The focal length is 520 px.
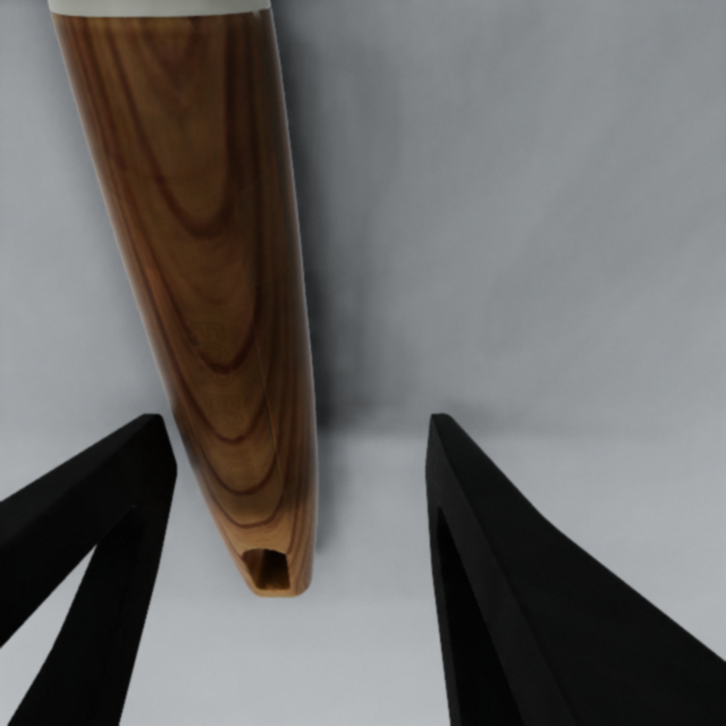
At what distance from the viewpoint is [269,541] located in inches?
4.05

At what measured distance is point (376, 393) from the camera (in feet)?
0.332

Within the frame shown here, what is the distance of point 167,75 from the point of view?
48 mm

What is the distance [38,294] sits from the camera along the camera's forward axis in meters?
0.087

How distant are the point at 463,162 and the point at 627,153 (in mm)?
23

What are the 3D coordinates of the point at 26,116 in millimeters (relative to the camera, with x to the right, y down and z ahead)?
(-45, -33, 70)

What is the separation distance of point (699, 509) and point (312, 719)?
16.5 cm

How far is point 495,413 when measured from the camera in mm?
105

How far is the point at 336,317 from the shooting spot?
90mm

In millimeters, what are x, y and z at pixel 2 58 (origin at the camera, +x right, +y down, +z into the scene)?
(-45, -38, 66)

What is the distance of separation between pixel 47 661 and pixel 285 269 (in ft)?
0.201

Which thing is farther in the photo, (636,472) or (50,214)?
(636,472)

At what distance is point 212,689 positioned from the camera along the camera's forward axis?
185 millimetres

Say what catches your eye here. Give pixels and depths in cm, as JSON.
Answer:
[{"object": "kitchen utensil", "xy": [231, 295], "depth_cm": 6.4}]

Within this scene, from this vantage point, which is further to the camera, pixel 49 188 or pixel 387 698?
pixel 387 698

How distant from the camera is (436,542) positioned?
0.080m

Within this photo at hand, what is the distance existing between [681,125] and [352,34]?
0.046 meters

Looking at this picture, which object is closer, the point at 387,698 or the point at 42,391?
the point at 42,391
